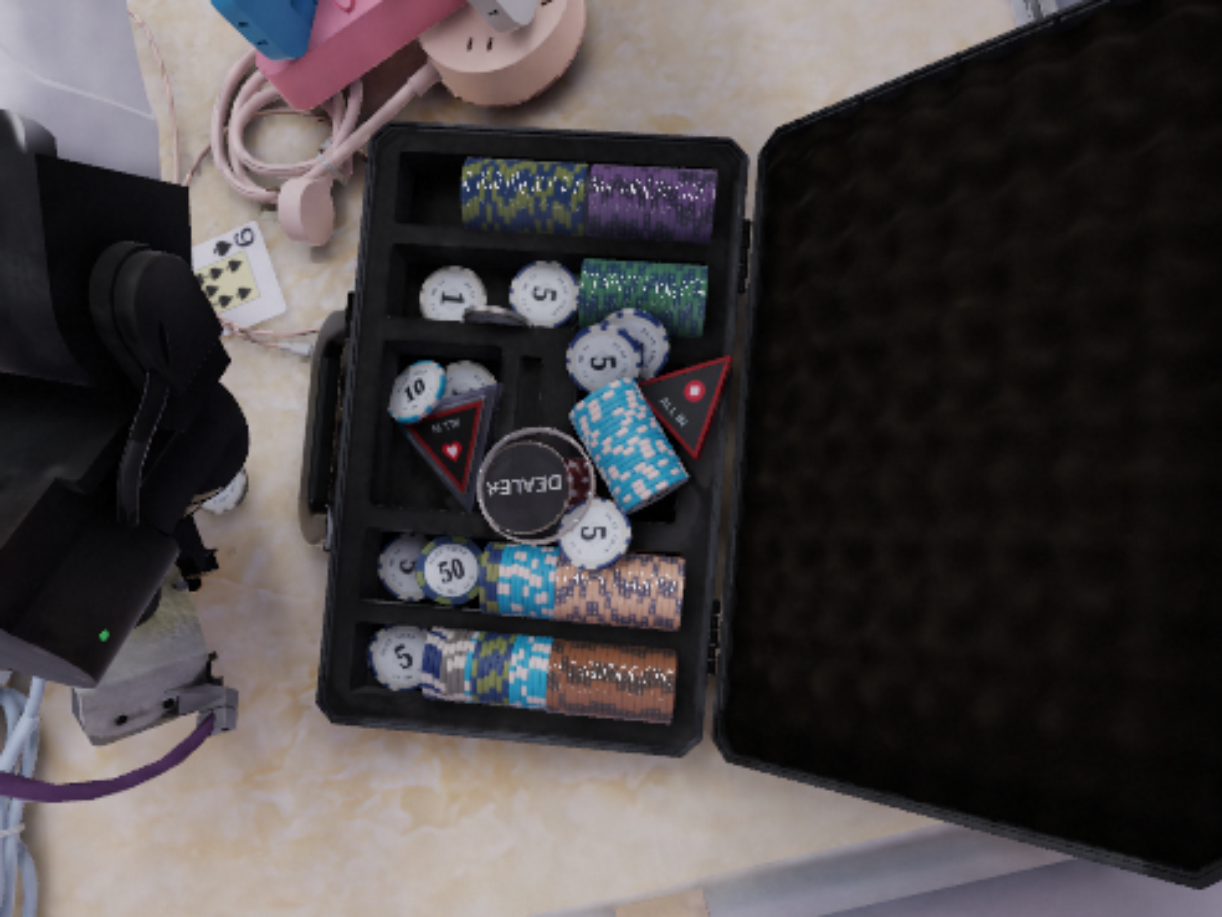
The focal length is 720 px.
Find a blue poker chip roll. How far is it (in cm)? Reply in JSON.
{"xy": [656, 468], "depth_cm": 36.0}
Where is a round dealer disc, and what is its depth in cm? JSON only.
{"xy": [515, 478], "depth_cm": 38.2}
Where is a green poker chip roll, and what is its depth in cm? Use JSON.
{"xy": [689, 289], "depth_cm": 37.3}
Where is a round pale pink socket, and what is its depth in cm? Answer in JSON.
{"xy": [478, 50], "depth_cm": 42.2}
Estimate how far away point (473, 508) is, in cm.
41.1
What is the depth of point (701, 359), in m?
0.39
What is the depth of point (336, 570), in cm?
39.5
